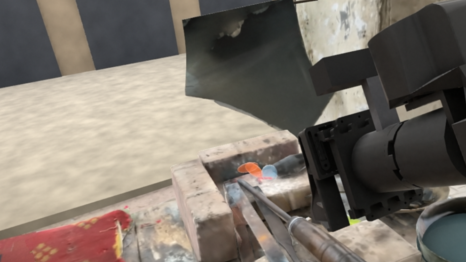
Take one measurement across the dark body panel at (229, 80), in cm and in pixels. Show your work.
Physical size ~ 32.6 cm
Edges: (184, 90), (311, 63)
Size in pixels = sqrt((311 - 184)**2 + (90 - 63)**2) = 130 px
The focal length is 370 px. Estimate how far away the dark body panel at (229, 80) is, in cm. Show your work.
Distance = focal length * physical size / size in pixels = 370 * 32.6 / 130 = 92.8 cm
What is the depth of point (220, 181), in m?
0.719
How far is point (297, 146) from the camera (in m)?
0.749
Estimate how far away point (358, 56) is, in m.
0.309
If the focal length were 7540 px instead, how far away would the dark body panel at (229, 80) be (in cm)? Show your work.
Distance = focal length * physical size / size in pixels = 7540 * 32.6 / 130 = 1890.8 cm
